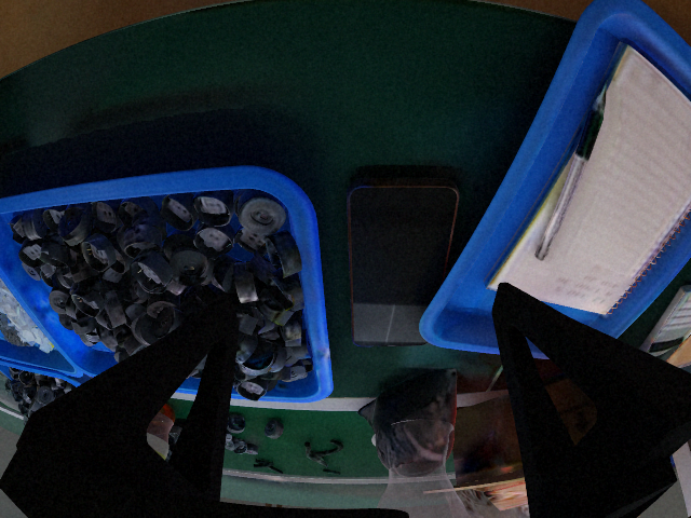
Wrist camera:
How far away does the black phone at (422, 213) sit from the point where this was shot?
Options: 21.8 centimeters | 14.7 centimeters
21.8 centimeters
At what distance from the camera does the surface at (219, 233) appear?
Options: 8.6 centimeters | 37.9 centimeters | 23.1 centimeters | 14.1 centimeters
23.1 centimeters
I want the one farther from the camera, the pen at (570, 182) or the housing at (56, 254).
Options: the pen | the housing
the housing
Checking: how far is the surface at (499, 292) from my camera right now?
Options: 21.5 centimeters | 11.1 centimeters | 41.7 centimeters | 5.7 centimeters
11.1 centimeters
What distance separates the surface at (57, 375) from the camera?
Options: 67.7 centimeters | 36.5 centimeters | 19.7 centimeters | 10.6 centimeters
36.5 centimeters
How much distance lies between the pen at (570, 182) and the black phone at (422, 213), point to point?
Options: 5.1 centimeters | 2.7 centimeters | 9.8 centimeters
9.8 centimeters
Could you tell me how far apart the surface at (57, 375) and the surface at (499, 292) really are?
Options: 53.7 centimeters | 80.7 centimeters | 121.1 centimeters | 35.8 centimeters
53.7 centimeters
